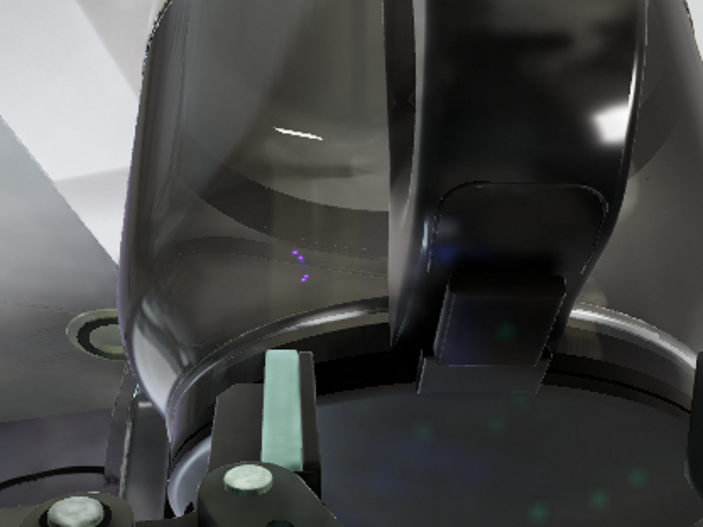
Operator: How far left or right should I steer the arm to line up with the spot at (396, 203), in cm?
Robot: 1.4 cm to the left.
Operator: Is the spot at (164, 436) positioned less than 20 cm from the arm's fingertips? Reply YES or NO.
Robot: NO.
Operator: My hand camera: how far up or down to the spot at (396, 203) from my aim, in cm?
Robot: 2.4 cm up.
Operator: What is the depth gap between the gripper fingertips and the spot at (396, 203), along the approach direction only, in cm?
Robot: 2.7 cm.
